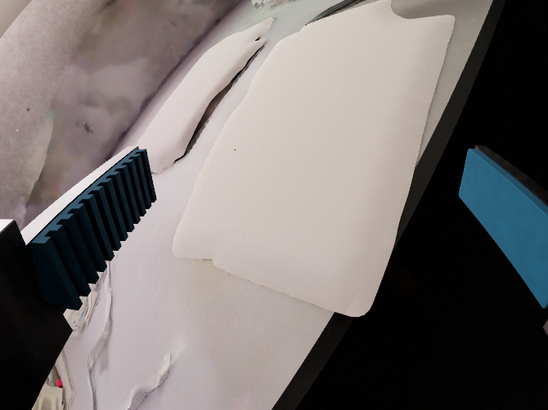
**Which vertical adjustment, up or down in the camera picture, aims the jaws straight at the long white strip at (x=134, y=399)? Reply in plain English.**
In the wrist camera image, pointing straight at the long white strip at (x=134, y=399) requires the gripper to move down.

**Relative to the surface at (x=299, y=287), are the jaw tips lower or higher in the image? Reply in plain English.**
The jaw tips are higher in the image.

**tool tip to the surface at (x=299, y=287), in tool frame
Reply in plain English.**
The gripper-frame move from the fingertips to the surface at (x=299, y=287) is 0.6 centimeters left, 16.1 centimeters down and 12.6 centimeters forward.

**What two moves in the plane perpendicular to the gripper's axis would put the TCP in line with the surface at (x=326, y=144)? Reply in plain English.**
The alignment correction needed for the surface at (x=326, y=144) in the gripper's own frame is 2.3 centimeters right and 7.5 centimeters down.

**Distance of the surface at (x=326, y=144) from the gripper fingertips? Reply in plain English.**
The surface at (x=326, y=144) sits 26.6 centimeters from the gripper's fingertips.

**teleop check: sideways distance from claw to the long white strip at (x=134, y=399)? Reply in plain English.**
With respect to the gripper tips, the lateral displacement of the long white strip at (x=134, y=399) is 22.2 centimeters left.

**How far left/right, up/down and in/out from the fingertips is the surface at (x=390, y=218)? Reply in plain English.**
Relative to the gripper's fingertips, the surface at (x=390, y=218) is positioned 6.8 centimeters right, 10.0 centimeters down and 14.0 centimeters forward.

